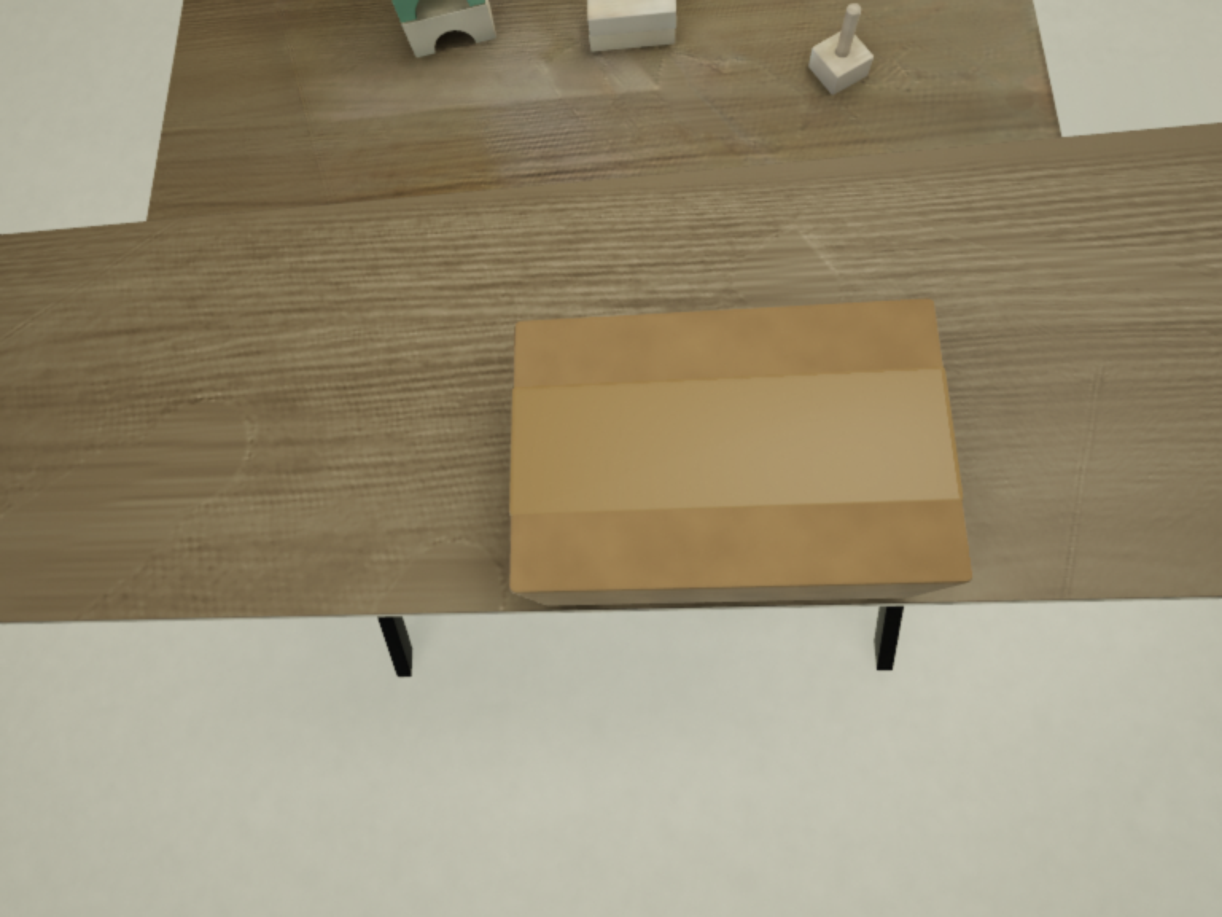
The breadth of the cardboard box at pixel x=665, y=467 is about 10 centimetres.
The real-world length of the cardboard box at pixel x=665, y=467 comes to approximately 15 centimetres.
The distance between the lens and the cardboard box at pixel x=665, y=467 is 25 centimetres.
